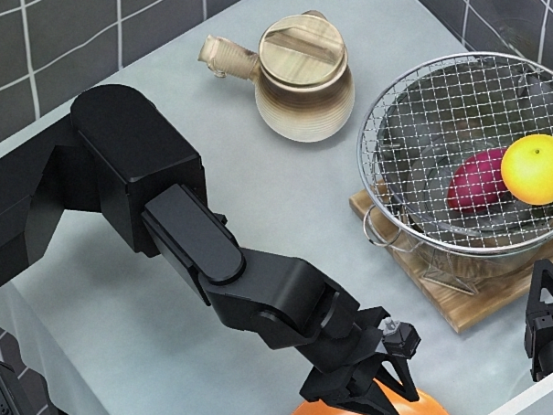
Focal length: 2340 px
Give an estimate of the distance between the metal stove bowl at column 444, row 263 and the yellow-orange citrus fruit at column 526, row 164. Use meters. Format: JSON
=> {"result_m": 0.19}
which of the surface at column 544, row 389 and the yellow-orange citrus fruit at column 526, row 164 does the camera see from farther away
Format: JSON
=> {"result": "yellow-orange citrus fruit at column 526, row 164"}
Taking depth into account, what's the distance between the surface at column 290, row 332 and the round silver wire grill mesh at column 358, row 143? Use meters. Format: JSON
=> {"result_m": 0.34}
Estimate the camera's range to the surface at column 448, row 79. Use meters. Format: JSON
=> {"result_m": 2.55}
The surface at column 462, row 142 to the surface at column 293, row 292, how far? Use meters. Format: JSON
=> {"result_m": 0.36}
